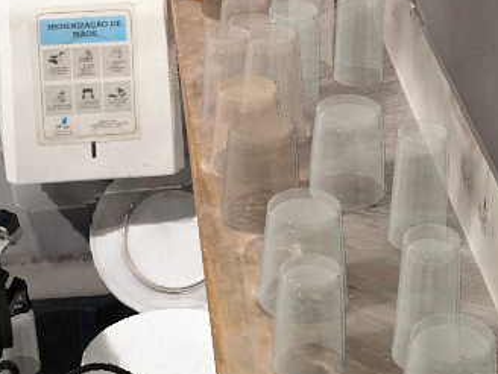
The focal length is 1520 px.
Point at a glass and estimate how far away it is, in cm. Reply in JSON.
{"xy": [365, 41], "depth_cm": 199.5}
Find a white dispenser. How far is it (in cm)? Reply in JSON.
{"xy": [59, 67], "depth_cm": 225.8}
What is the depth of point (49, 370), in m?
2.382
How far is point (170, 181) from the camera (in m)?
2.481
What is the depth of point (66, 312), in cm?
252.5
